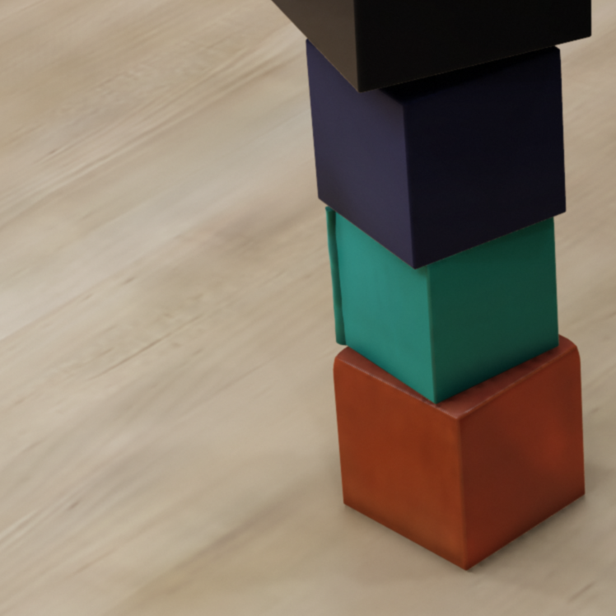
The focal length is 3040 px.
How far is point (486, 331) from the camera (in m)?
0.83
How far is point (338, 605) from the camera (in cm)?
84.3
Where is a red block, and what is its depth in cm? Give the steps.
Pixel: (513, 445)
Endpoints: (340, 462), (583, 448)
Apparent span = √((583 - 340)² + (462 - 448)²) = 243 px
Real span ≈ 6.9 cm
Distance = focal length × real span / apparent span = 3040 × 6.9 / 243 = 86.3 cm
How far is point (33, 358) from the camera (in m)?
0.97
